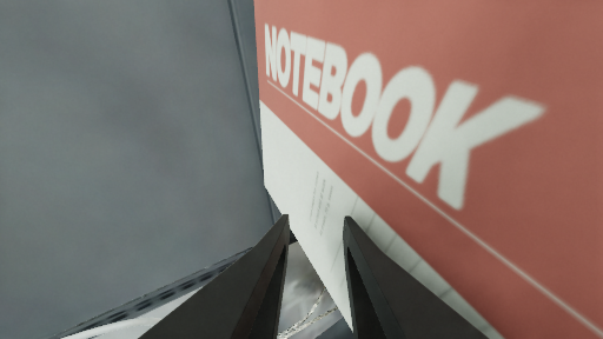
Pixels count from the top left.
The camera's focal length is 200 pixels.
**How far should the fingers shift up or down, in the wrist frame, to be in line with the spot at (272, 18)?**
up: 96 millimeters

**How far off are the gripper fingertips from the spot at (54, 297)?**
291 millimeters

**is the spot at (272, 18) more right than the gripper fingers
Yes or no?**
no

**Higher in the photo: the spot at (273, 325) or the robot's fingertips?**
the robot's fingertips

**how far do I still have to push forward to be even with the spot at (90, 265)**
40 millimeters

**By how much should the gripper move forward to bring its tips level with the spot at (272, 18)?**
64 millimeters

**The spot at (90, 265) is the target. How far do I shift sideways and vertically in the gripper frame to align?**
left: 231 millimeters and down: 114 millimeters

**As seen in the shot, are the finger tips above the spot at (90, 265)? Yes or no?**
yes

